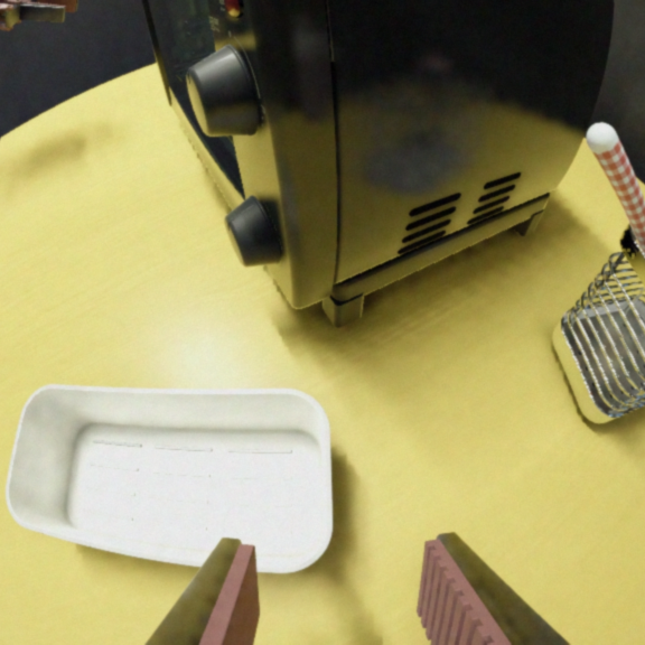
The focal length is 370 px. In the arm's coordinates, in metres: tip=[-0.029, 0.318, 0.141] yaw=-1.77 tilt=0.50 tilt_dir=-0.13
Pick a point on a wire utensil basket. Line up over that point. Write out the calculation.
Wire utensil basket: at (622, 349)
Where the gripper would land: (335, 557)
Gap right in the image ~ 0.198 m
Gap up in the image ~ 0.099 m
Image right, in the arm's axes = (cos(yaw), sin(yaw)) = (cos(-1.77), sin(-1.77)) = (-0.198, -0.980)
Image up, in the arm's axes = (-sin(yaw), cos(yaw)) = (0.980, -0.198)
Move = gap right * image right + gap up * image up = 0.198 * (-0.198, -0.980) + 0.099 * (0.980, -0.198) = (0.058, -0.214) m
Goal = tip + move = (-0.029, 0.318) + (0.058, -0.214) = (0.029, 0.104) m
Length of the move = sqrt(0.058**2 + (-0.214)**2) = 0.222 m
Lined up to begin with (within 0.02 m)? 0.222 >= 0.02, so no
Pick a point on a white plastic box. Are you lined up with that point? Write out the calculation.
White plastic box: at (186, 467)
Where the gripper would land: (335, 557)
Gap right in the image ~ -0.078 m
Gap up in the image ~ 0.044 m
Image right, in the arm's axes = (cos(yaw), sin(yaw)) = (cos(-1.77), sin(-1.77)) = (-0.198, -0.980)
Image up, in the arm's axes = (-sin(yaw), cos(yaw)) = (0.980, -0.198)
Move = gap right * image right + gap up * image up = -0.078 * (-0.198, -0.980) + 0.044 * (0.980, -0.198) = (0.059, 0.068) m
Goal = tip + move = (-0.029, 0.318) + (0.059, 0.068) = (0.030, 0.386) m
Length of the move = sqrt(0.059**2 + 0.068**2) = 0.090 m
Lined up (within 0.02 m)? 0.090 >= 0.02, so no
